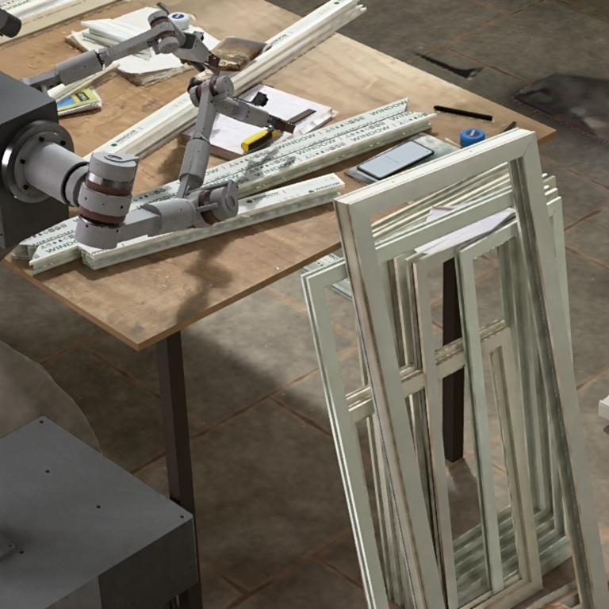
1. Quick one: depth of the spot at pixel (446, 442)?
About 5.33 m.
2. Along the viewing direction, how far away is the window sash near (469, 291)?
About 4.46 m.
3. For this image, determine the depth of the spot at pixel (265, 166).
About 4.66 m.
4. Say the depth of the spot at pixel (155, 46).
About 4.60 m.
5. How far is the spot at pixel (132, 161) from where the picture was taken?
About 3.85 m.
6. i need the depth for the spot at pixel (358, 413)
About 4.39 m.
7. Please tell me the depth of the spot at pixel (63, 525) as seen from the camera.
About 4.56 m.
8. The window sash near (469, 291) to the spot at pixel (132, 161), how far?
About 0.96 m.
